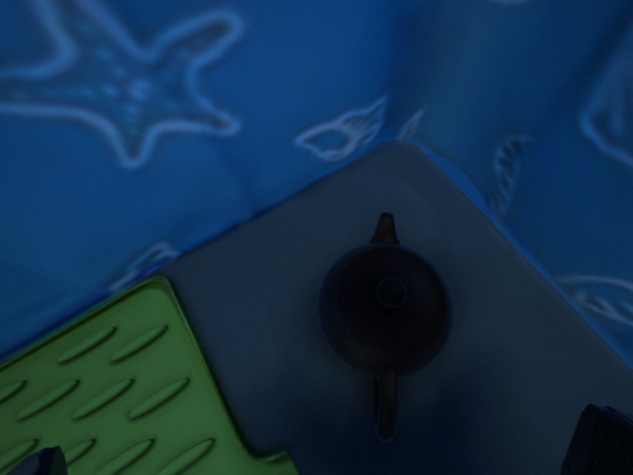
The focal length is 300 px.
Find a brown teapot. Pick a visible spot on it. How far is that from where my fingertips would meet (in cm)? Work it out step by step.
Where the fingertips would meet: at (314, 423), depth ≈ 8.5 cm
Brown teapot: at (383, 373), depth ≈ 15.2 cm
Ahead = object depth − fingertip depth = 15.2 − 8.5 = 6.7 cm
Right of the fingertips ≈ 3.5 cm
Down from the fingertips ≈ 1.6 cm
Total distance = √(ahead² + right² + down²) = √(6.7² + 3.5² + 1.6²) = 7.7 cm
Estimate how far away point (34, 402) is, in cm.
19.8
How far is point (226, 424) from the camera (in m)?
0.188
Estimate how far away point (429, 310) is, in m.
0.151
